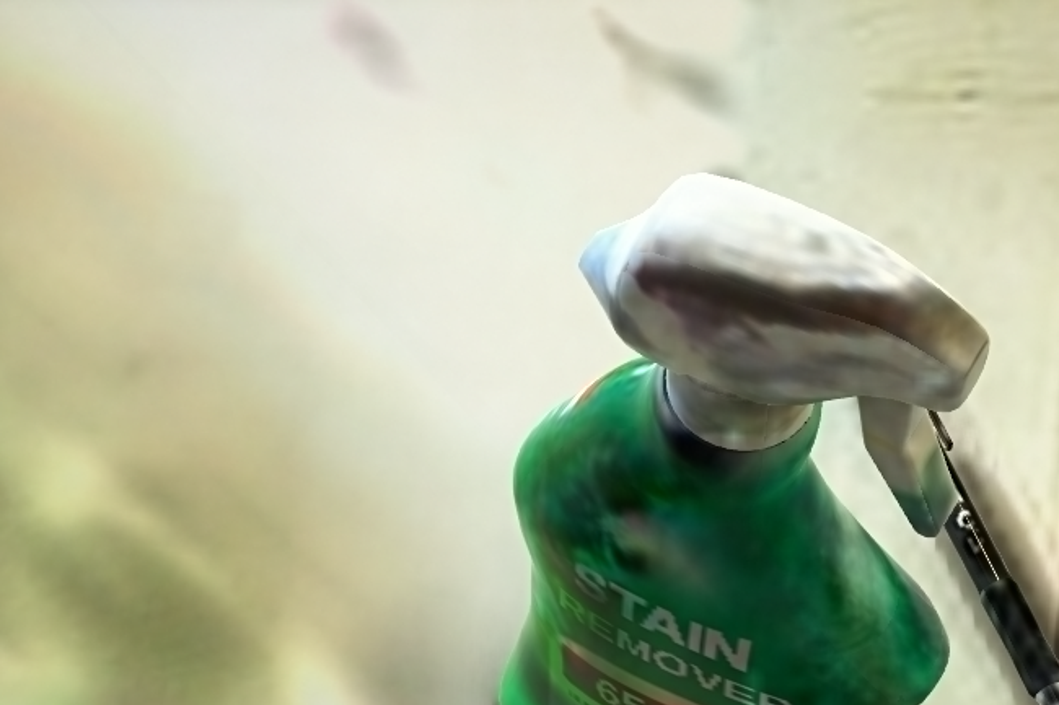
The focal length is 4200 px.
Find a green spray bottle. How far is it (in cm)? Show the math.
Location: (790, 689)
Endpoints: (531, 601), (946, 665)
Span in pixels = sqrt((946 - 531)**2 + (665 - 601)**2) = 420 px
Physical span ~ 10.9 cm
Depth = focal length * physical span / span in pixels = 4200 * 10.9 / 420 = 109.0 cm
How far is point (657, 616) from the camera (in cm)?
101.3
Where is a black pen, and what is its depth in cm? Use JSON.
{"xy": [991, 569], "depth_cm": 114.7}
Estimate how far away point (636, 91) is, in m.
1.235
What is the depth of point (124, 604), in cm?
115.2
